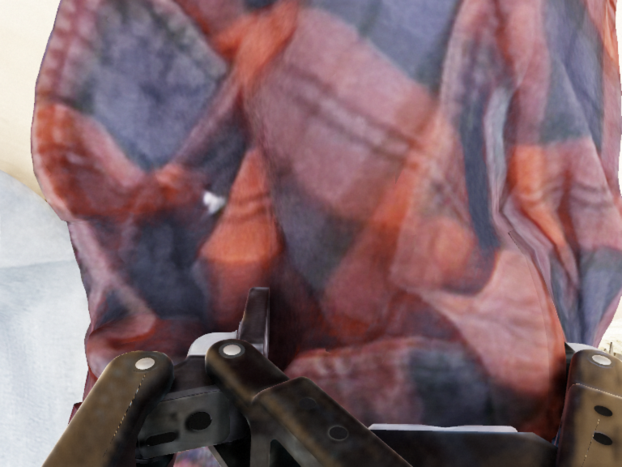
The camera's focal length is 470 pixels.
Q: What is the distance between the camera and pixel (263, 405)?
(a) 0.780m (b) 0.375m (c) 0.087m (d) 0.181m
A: c
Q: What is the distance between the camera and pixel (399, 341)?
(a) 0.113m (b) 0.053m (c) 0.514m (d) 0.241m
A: a
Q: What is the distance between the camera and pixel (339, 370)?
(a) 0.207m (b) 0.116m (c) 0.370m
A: b
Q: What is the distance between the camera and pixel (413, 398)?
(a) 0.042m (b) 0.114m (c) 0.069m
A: b
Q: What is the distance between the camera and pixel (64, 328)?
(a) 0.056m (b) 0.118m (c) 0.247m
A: c
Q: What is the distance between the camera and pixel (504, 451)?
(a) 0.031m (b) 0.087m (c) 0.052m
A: b
